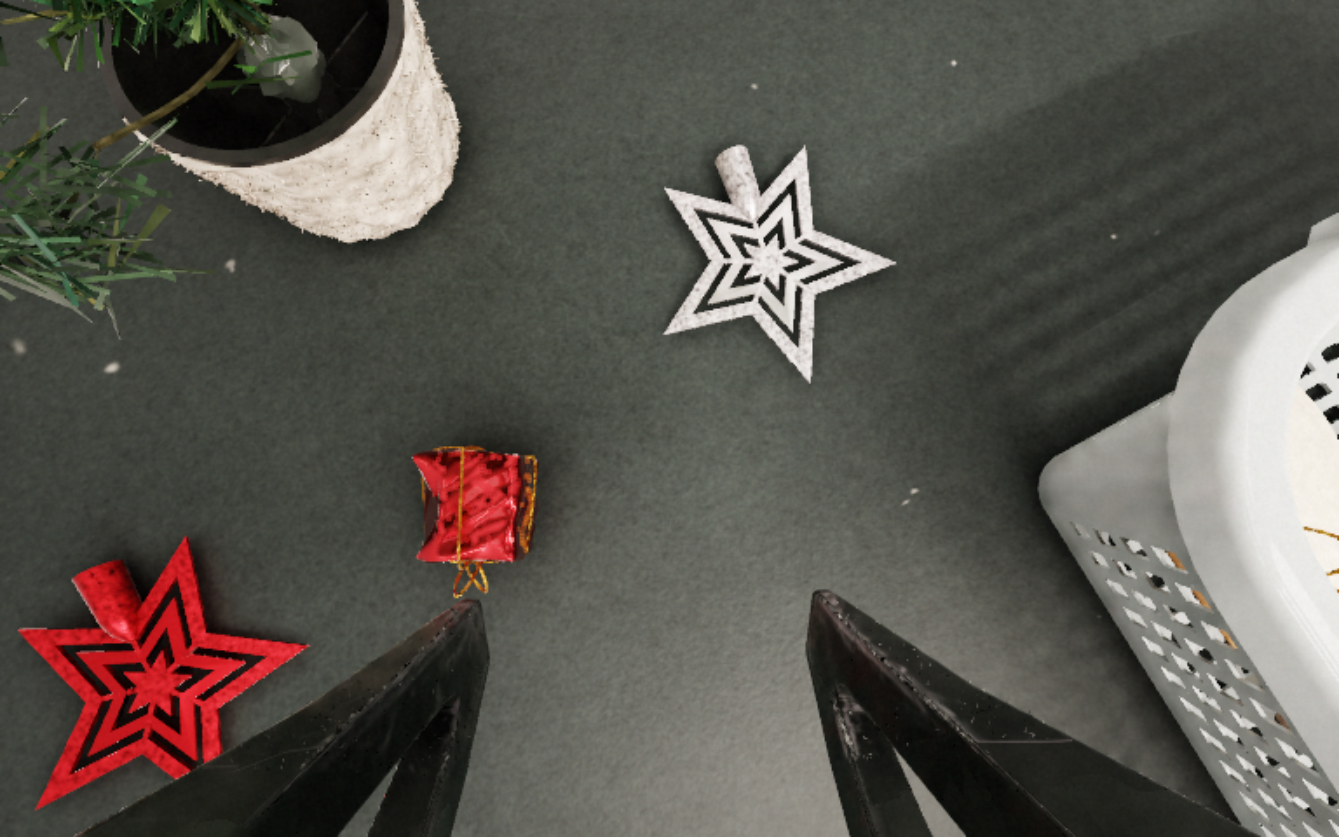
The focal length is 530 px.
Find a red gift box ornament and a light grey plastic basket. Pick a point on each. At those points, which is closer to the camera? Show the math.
Red gift box ornament: pixel (466, 480), depth ≈ 16.3 cm
Light grey plastic basket: pixel (1214, 469), depth ≈ 9.7 cm
Compare the depths: 9.7 < 16.3
Closer: light grey plastic basket
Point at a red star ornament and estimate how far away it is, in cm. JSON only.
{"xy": [96, 588], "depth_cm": 18.1}
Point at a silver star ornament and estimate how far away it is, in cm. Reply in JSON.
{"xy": [766, 265], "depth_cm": 20.6}
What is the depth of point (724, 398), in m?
0.204
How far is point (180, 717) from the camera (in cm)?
18.7
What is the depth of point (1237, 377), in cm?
9.7
